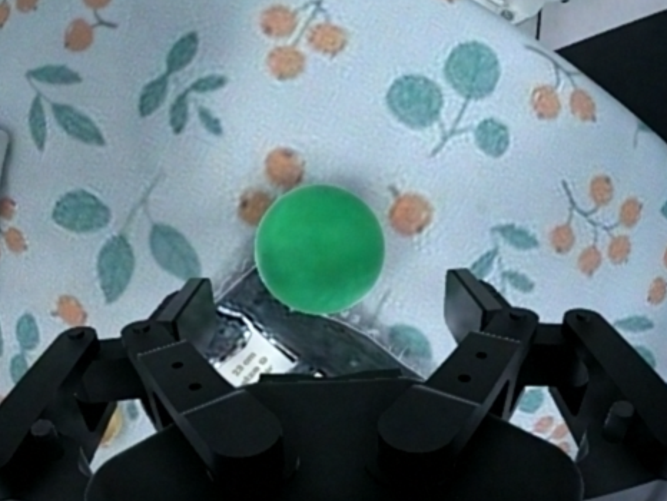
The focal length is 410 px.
1. Guess how far the green ball at column 321, row 265 is from the lens. Tell me briefly.
Maybe 0.163 metres.
2. Is the spot at pixel column 238, row 339 sitting left or right of the fingertips? Tell me briefly.
Looks like left.
3. What's the forward offset of the spot at pixel column 238, row 339 from the fingertips along the tool axis? Tell me briefly.
0.052 metres.
4. In the gripper's own coordinates, how far up or down is the green ball at column 321, row 265 from its approach axis? Tell me briefly.
That's 0.006 metres up, gripper frame.
5. How far does the green ball at column 321, row 265 sit to either side of the jaws? Tell me briefly.
From here, 0.003 metres left.
